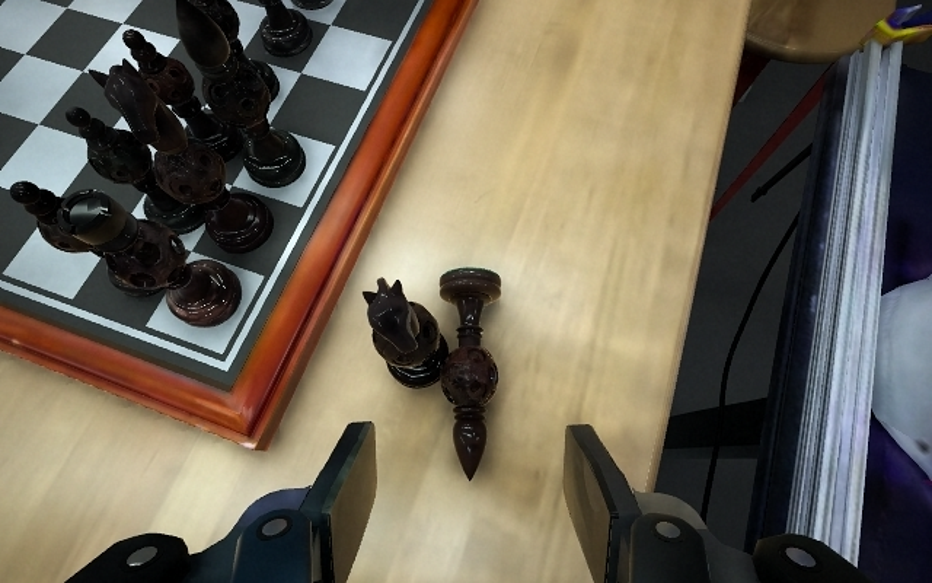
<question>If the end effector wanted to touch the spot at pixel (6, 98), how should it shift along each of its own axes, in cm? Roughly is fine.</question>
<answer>left: 26cm, up: 12cm, forward: 15cm</answer>
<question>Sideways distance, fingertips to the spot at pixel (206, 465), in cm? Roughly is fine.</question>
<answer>left: 12cm</answer>
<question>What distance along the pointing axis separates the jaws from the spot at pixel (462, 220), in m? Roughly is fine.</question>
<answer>0.14m</answer>
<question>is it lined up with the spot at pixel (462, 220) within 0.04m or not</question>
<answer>no</answer>
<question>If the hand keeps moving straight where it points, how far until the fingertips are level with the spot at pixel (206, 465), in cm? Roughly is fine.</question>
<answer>7cm</answer>
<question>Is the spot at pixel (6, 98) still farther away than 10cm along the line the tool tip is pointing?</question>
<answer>yes</answer>
